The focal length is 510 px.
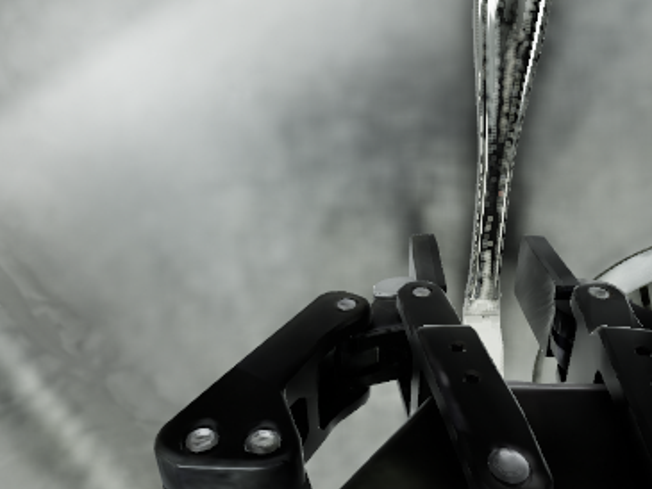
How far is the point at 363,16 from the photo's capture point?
15.1 centimetres

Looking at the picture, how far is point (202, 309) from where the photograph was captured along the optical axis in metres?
0.19

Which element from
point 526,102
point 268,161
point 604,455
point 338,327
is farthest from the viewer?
point 268,161

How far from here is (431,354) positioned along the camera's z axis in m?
0.09

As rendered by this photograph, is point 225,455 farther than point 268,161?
No

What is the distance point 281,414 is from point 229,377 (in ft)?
0.05

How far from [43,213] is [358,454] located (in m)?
0.15

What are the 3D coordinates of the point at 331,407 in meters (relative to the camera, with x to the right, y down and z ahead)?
(0.002, 0.039, 0.119)

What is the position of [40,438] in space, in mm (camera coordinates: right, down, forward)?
(-119, 81, 213)

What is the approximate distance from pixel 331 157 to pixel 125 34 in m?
0.07

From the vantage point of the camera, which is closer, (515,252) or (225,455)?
(225,455)

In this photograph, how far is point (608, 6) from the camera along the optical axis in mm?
143

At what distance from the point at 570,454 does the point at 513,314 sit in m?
0.11

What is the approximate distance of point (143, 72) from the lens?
0.16 metres

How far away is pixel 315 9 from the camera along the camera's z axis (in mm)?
152

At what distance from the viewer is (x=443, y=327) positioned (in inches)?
3.90

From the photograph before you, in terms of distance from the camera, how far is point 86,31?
0.527ft
